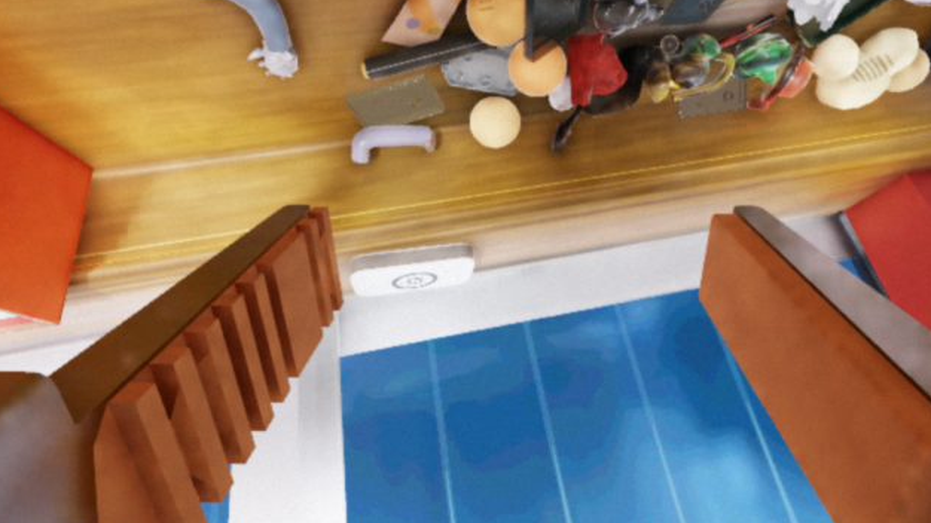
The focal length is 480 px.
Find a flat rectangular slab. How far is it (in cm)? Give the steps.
Pixel: (426, 103)
Endpoints: (355, 115), (436, 91)
Size in the image = sqrt((436 - 355)^2 + (115 - 91)^2) = 84 px
Physical size ≈ 6.4 cm
Depth = focal length * physical size / size in the image = 480 * 6.4 / 84 = 36.6 cm
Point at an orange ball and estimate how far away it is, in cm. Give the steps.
Pixel: (506, 6)
Endpoints: (466, 9), (524, 9)
Size in the image = 524 - 466 = 58 px
Physical size ≈ 3.2 cm
Depth = focal length * physical size / size in the image = 480 * 3.2 / 58 = 26.5 cm
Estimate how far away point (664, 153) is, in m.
0.39
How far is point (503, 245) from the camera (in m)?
0.40
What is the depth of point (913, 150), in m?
0.39
